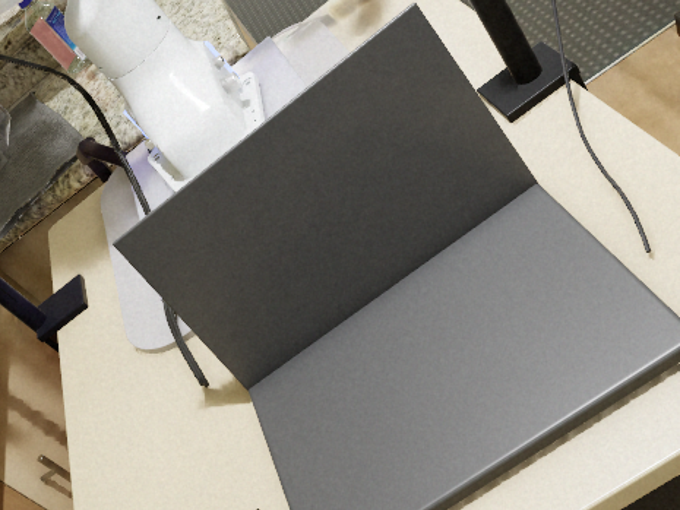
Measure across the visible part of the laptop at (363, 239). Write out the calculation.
Physical span ~ 34.6 cm
Edges: (280, 108), (510, 470)
Apparent span = sqrt((510 - 280)**2 + (470 - 108)**2) = 429 px
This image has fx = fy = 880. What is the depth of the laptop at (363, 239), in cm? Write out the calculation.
Depth = focal length * physical span / apparent span = 880 * 34.6 / 429 = 71.0 cm
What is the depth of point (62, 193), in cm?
149.0
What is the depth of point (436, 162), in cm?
77.0
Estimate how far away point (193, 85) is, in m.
1.08
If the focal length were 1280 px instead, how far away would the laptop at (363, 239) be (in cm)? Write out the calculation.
Depth = focal length * physical span / apparent span = 1280 * 34.6 / 429 = 103.2 cm
